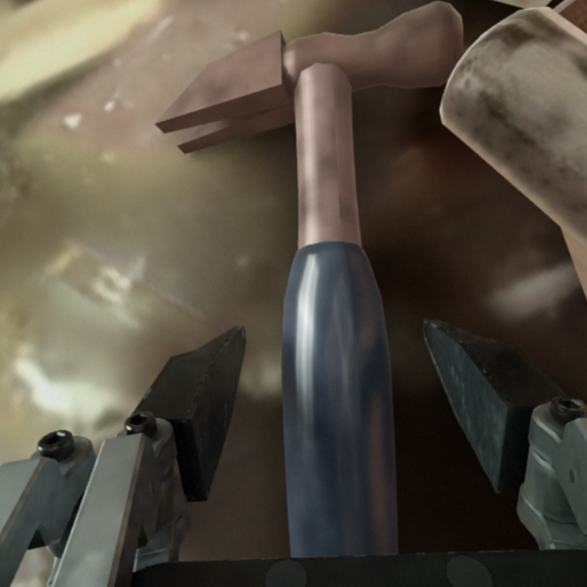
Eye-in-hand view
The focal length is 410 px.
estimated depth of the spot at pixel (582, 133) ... 9.3cm
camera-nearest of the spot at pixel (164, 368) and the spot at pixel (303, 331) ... The spot at pixel (164, 368)
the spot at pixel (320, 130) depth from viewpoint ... 13.7cm
